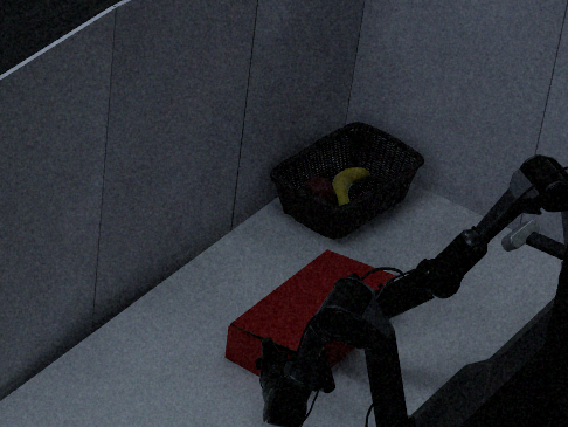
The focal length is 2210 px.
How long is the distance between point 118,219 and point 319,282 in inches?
15.58

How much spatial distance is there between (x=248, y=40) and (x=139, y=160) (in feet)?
1.04

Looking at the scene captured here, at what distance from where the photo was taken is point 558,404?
398.9cm

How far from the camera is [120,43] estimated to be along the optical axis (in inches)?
147.99

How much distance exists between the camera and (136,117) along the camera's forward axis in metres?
3.90

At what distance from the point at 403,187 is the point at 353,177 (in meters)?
0.11

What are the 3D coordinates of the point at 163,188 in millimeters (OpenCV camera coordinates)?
(-224, -45, 4076)

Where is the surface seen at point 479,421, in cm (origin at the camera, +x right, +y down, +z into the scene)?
(34.8, 37.0, 392.6)

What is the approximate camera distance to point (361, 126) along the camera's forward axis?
4.53m

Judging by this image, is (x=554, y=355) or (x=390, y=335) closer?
(x=390, y=335)

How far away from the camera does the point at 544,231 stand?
4413 millimetres

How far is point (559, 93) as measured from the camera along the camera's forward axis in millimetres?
4249

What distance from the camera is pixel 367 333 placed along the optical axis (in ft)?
11.42

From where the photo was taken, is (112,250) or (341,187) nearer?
(112,250)

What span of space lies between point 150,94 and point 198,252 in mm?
482

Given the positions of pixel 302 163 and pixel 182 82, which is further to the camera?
pixel 302 163

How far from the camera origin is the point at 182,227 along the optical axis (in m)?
4.19

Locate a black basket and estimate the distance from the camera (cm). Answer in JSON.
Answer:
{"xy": [306, 205], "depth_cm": 432.4}
